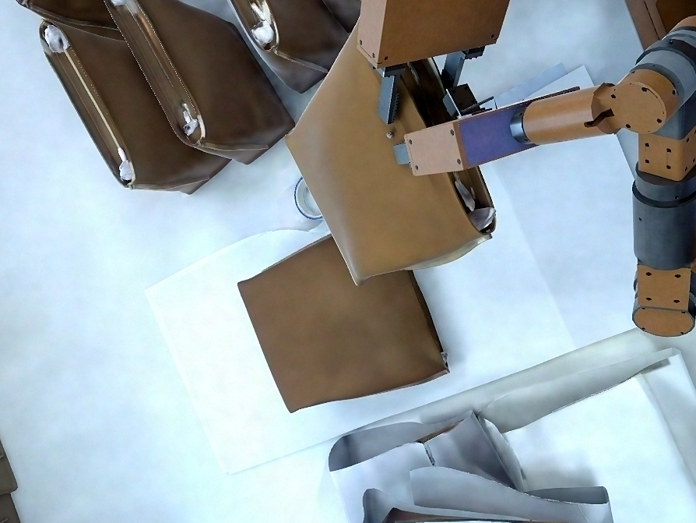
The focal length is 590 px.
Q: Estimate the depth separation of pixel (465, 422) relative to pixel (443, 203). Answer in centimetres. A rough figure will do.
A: 37 cm.
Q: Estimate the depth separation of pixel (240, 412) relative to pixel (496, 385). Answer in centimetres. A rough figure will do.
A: 19 cm.
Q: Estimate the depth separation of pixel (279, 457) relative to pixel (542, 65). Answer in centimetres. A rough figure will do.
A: 25 cm.
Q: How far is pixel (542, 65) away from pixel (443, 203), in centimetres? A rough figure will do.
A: 50 cm.
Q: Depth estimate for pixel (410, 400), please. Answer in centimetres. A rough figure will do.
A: 115 cm.
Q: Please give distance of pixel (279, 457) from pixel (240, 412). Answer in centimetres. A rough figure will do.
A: 13 cm.
